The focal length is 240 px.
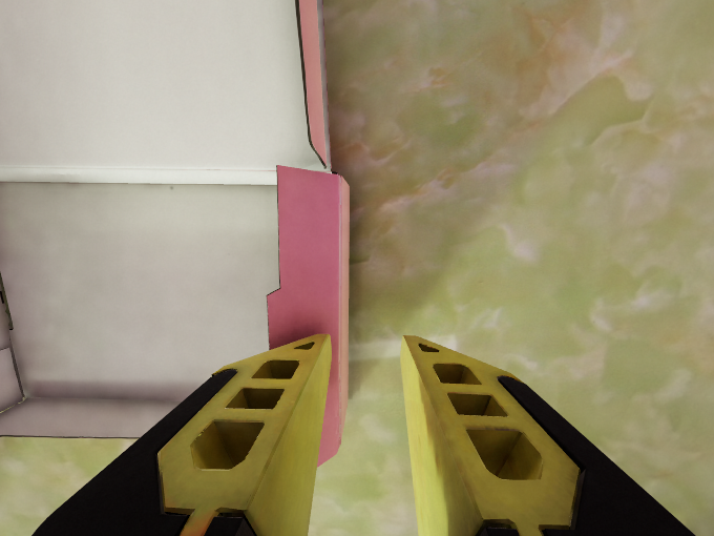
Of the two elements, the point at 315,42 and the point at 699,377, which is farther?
the point at 699,377

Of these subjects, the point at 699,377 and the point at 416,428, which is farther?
the point at 699,377

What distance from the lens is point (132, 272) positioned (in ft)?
0.440

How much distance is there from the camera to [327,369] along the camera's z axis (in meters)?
0.088

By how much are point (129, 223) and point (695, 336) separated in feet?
1.057

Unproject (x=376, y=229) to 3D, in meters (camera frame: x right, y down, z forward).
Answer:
(0.011, -0.021, 0.131)

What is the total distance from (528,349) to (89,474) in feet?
0.950

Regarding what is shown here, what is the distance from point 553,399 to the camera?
5.69 inches

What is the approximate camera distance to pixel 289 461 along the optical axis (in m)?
0.049

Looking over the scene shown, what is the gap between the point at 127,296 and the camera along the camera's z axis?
0.448 ft

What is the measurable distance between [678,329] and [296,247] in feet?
0.707

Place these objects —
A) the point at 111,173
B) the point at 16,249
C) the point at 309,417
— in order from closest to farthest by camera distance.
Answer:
the point at 309,417
the point at 111,173
the point at 16,249

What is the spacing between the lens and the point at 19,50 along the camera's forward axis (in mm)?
79

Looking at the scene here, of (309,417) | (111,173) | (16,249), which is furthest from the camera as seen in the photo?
(16,249)

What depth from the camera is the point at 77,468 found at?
0.160 meters

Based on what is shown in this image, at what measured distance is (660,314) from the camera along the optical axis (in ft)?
0.442

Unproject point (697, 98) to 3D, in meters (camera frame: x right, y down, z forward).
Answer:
(0.170, -0.085, 0.117)

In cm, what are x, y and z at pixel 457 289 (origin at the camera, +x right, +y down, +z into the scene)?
(5.7, 1.2, 13.5)

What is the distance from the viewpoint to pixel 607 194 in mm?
125

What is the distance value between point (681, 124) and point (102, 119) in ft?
0.858

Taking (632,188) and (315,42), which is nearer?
(315,42)

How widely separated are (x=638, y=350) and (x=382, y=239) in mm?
162

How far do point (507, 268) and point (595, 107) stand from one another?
0.090m
